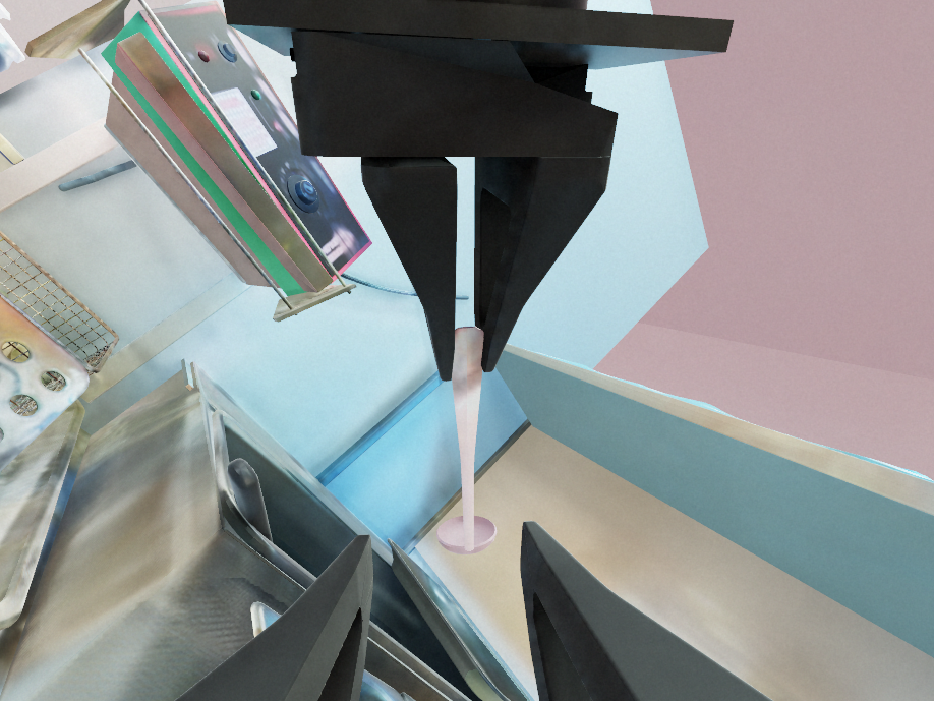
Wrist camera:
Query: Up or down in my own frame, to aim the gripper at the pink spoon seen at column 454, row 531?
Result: down
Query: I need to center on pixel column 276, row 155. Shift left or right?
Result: left
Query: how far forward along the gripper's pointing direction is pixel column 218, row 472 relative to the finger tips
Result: 24.4 centimeters
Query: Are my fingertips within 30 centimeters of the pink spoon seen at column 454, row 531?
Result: yes
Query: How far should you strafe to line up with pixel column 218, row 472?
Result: left: 18.7 centimeters
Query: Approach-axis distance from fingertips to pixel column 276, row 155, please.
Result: 38.2 centimeters
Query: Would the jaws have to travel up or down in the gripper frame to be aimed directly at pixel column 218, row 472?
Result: down
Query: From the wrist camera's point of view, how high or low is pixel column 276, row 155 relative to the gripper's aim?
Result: up: 10.9 centimeters
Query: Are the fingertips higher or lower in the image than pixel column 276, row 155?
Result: lower
